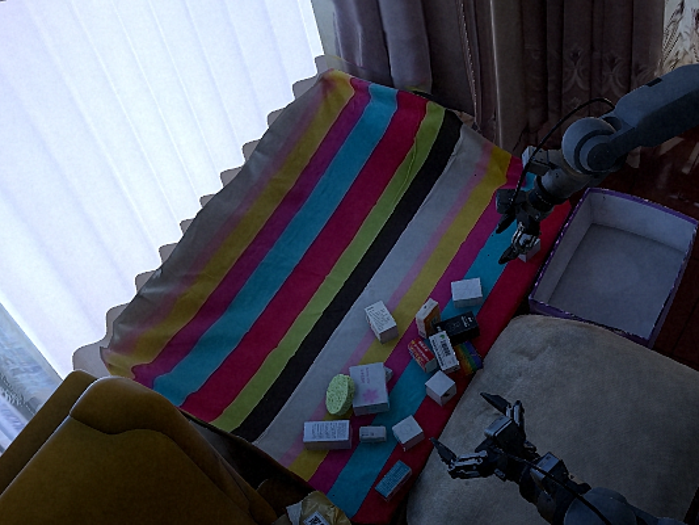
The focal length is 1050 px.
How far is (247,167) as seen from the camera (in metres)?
2.207

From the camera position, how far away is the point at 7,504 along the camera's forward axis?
1461 millimetres

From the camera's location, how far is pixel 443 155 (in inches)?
89.66

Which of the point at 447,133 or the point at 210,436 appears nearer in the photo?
the point at 210,436

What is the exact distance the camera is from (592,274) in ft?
7.246

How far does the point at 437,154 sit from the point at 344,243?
287 millimetres

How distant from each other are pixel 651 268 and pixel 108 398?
3.935ft

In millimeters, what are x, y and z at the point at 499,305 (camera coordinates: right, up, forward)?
(297, -85, 2078)

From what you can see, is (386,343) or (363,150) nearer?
(386,343)

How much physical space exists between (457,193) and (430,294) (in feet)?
0.867

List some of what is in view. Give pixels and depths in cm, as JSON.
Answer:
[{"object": "green round sponge", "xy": [341, 387], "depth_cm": 196.7}, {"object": "white block", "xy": [467, 289], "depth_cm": 207.7}, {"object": "purple storage box", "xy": [607, 255], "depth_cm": 223.1}, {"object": "black box", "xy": [458, 326], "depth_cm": 202.0}, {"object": "small white box", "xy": [409, 429], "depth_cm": 191.3}]

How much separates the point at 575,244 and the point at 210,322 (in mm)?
790

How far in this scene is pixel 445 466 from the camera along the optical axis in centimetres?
186.5

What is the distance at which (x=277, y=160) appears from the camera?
7.359 feet

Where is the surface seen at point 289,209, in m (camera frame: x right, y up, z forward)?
(-0.129, 0.113, 2.239)

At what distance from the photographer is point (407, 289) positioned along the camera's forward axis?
2.135 metres

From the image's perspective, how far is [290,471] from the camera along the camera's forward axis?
184.7 centimetres
